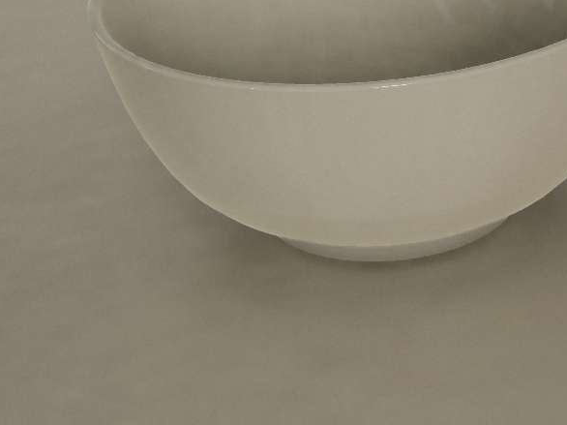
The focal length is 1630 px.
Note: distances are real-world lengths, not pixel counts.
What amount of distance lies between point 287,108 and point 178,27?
0.091 m

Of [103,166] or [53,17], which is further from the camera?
[53,17]

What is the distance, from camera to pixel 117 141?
1.375 feet

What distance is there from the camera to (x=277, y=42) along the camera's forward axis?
400 millimetres

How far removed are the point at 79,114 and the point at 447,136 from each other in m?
0.159

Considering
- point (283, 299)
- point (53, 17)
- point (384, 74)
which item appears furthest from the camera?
point (53, 17)

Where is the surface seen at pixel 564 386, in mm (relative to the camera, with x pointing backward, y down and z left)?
(-302, 32, -52)

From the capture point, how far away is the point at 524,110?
30.6cm

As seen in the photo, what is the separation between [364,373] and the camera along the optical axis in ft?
1.026

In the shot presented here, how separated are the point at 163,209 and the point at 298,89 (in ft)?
0.306

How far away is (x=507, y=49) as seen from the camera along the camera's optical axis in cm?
39.1

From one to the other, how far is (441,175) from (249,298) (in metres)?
0.055

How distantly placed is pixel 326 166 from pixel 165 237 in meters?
0.073

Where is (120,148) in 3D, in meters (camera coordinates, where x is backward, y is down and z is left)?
(-0.415, -0.016, 0.041)

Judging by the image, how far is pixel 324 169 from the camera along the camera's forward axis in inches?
12.15

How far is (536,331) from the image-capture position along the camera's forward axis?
319 mm

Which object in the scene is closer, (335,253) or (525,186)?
(525,186)

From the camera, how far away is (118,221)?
380 mm

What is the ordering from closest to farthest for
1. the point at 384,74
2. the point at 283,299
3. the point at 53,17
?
the point at 283,299 < the point at 384,74 < the point at 53,17

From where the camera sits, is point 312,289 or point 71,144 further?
point 71,144

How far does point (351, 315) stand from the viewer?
33.2 centimetres

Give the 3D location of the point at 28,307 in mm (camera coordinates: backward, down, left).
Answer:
(-349, 20, 54)

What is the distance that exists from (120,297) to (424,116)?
86mm
